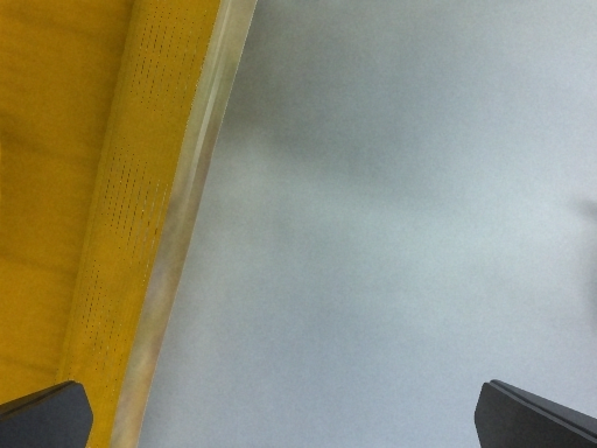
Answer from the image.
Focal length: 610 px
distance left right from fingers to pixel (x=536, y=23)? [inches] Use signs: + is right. +3.4
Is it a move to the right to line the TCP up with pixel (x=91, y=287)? No.
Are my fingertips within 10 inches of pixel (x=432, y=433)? Yes.
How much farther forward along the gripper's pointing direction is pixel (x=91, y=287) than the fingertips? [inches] 3.6
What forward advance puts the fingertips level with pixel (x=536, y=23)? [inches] 5.6
